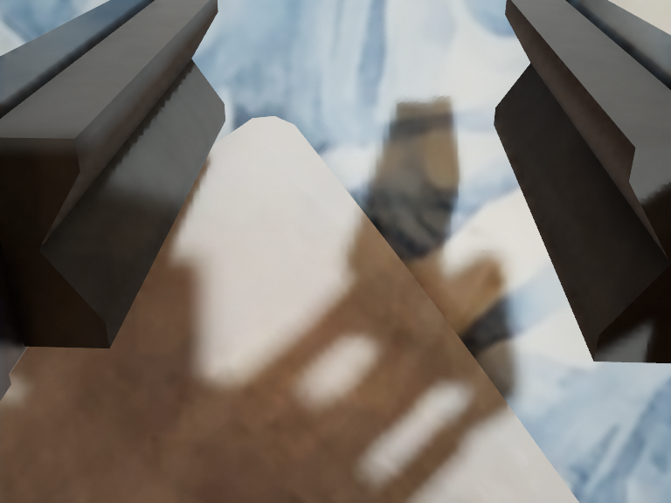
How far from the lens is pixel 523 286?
0.168 meters

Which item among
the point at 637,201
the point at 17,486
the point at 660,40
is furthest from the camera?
the point at 17,486

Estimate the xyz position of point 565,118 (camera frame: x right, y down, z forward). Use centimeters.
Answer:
(2.8, -1.6, 9.3)

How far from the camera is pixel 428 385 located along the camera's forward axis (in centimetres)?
16.1

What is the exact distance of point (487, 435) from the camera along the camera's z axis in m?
0.163

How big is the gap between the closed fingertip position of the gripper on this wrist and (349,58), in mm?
51

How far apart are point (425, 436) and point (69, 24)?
4.27 inches

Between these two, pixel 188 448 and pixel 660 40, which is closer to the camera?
pixel 660 40

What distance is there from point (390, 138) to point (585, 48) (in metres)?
0.085

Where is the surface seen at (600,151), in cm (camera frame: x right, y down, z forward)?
(2.4, -0.9, 7.0)

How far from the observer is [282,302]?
15.7cm

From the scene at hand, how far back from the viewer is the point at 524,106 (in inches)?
4.21

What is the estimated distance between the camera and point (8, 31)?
0.159 meters

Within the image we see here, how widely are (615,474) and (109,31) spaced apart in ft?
0.453

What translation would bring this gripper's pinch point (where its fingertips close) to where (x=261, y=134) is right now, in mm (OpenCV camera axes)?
(-19, 6, 41)

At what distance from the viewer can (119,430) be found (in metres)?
0.153

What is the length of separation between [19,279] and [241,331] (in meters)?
0.093

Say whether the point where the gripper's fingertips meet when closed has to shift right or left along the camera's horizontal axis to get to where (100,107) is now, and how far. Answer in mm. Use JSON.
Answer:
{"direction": "left", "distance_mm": 23}

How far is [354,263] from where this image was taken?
0.524 ft

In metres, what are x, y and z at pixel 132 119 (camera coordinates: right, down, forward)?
(-0.020, -0.013, 0.077)

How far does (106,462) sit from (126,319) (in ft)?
0.093

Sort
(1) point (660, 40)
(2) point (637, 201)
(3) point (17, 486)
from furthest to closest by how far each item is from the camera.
(3) point (17, 486), (1) point (660, 40), (2) point (637, 201)

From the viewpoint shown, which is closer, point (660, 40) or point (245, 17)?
point (660, 40)

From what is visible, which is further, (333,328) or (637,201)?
(333,328)

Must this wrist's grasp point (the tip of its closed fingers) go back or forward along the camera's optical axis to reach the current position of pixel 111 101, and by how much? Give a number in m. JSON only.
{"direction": "back", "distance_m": 0.051}

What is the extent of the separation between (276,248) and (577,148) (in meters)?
0.082

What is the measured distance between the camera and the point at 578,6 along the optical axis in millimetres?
100
